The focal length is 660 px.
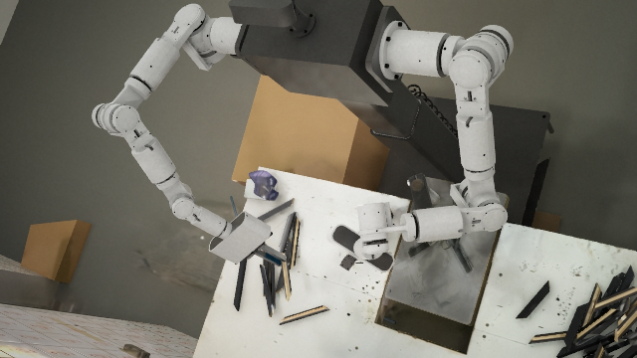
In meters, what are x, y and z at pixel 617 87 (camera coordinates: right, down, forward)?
(1.154, -0.355, 2.547)

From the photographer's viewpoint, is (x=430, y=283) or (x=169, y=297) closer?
(x=430, y=283)

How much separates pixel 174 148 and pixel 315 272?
185.1 cm

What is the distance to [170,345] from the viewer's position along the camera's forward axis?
2.728 meters

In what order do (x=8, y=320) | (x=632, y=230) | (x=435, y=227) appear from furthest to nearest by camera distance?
(x=632, y=230) > (x=8, y=320) > (x=435, y=227)

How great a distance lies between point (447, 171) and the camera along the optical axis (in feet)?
7.255

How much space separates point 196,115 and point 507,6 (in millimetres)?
1676

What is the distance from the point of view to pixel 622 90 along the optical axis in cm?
253.4

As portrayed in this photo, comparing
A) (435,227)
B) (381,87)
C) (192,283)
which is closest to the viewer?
(435,227)

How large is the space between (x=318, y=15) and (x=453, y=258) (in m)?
0.723

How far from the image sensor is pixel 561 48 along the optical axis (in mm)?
2696

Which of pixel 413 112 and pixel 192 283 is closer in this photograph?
pixel 413 112

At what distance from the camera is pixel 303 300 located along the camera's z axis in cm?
192.3

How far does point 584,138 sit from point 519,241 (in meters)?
1.066

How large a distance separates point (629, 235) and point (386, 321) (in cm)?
98.5

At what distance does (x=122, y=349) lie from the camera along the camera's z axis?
7.623ft

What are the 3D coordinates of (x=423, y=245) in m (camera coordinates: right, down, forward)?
(0.283, 0.178, 1.779)

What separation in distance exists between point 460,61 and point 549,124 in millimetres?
1238

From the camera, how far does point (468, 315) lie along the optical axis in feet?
5.494

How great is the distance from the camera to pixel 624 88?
2533mm

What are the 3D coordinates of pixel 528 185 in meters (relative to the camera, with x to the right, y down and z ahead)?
(0.735, 0.023, 2.317)

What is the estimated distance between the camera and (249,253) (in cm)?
178.6

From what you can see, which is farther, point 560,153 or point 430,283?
point 560,153
